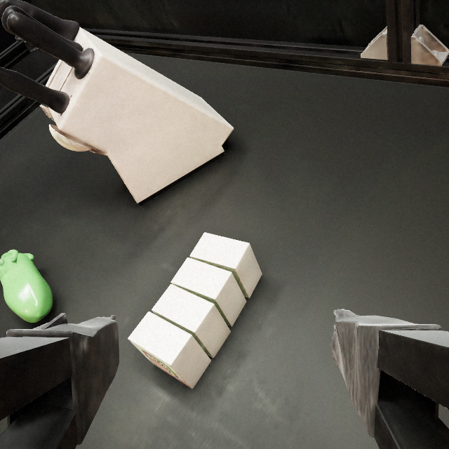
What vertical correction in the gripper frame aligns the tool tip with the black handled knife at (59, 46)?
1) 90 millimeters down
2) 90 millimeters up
2

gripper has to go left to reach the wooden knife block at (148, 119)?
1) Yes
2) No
1

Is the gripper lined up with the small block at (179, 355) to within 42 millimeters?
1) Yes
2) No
2

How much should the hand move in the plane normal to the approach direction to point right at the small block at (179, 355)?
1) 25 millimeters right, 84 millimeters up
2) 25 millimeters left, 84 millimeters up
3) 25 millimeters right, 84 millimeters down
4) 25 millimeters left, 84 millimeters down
4

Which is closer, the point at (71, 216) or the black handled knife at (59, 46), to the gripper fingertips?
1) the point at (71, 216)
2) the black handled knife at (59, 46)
2

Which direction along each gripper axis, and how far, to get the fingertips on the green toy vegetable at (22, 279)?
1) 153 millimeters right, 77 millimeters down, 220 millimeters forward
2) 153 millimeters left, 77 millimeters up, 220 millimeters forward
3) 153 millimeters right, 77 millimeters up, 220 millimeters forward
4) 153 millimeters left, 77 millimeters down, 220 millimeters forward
4

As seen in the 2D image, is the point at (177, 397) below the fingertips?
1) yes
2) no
1

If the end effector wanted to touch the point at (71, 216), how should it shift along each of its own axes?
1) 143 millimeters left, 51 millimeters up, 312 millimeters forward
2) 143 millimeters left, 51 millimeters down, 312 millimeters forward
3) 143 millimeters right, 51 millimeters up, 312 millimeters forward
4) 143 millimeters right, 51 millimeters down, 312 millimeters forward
2

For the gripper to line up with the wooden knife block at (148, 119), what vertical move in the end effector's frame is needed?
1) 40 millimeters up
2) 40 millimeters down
1

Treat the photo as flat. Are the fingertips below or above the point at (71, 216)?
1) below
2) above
1

